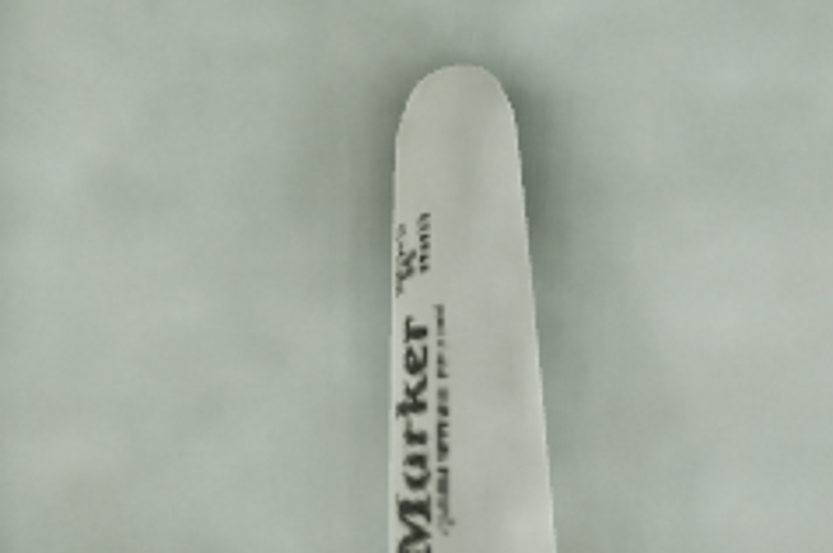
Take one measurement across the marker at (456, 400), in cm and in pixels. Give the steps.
Actual size ≈ 1.7 cm
Edges: (392, 402), (542, 398)
Apparent size = sqrt((542 - 392)^2 + (402 - 398)^2) = 150 px
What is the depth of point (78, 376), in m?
0.13
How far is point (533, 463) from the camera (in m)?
0.09
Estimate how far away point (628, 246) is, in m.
0.13
